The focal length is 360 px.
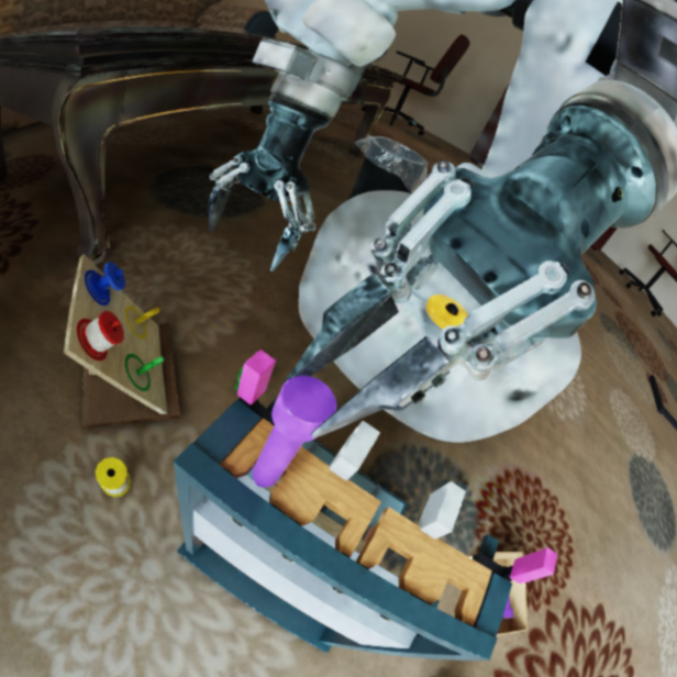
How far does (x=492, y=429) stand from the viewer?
0.60m

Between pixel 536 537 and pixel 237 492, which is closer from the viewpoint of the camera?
pixel 237 492

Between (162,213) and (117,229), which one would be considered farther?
(162,213)

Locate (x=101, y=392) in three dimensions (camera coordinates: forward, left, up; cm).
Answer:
(49.5, 38.0, -8.2)

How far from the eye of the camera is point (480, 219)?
0.451 feet

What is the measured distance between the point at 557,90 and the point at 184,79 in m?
0.68

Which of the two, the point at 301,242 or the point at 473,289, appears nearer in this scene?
the point at 473,289

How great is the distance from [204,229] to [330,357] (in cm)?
87.1

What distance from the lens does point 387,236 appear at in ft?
0.49

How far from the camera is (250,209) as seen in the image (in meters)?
1.03

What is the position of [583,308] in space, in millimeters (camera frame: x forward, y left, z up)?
(111, -88, 12)

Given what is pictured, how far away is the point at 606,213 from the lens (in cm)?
12.2

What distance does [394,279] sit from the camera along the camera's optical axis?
0.14 metres

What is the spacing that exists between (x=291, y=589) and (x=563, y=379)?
558 mm

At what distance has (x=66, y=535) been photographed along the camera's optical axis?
34.4 centimetres

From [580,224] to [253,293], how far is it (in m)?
0.73

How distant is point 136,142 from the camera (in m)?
1.17
